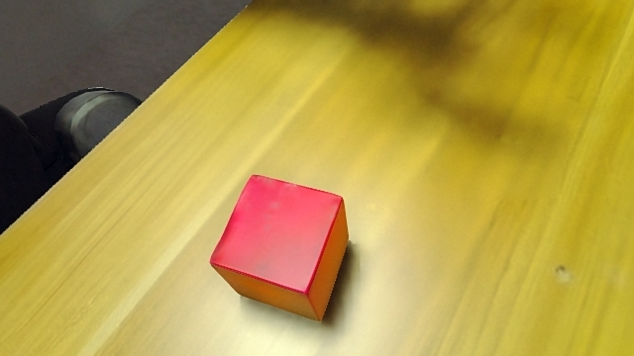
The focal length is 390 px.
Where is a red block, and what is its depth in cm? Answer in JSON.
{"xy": [286, 222], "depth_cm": 14.3}
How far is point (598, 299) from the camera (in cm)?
15.3
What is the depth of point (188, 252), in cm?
18.6
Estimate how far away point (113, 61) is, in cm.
152.7
